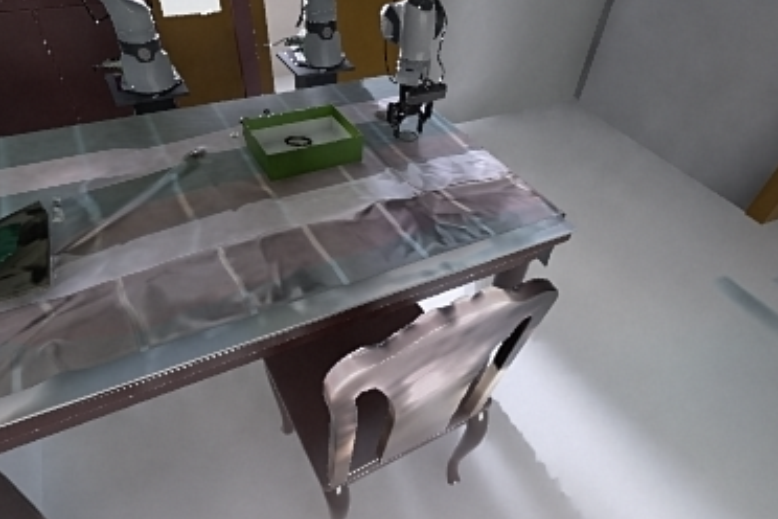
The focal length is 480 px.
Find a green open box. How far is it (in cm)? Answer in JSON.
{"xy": [270, 145], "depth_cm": 138.5}
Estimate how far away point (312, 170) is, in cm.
130.6
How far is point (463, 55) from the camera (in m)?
2.845
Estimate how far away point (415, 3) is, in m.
1.184
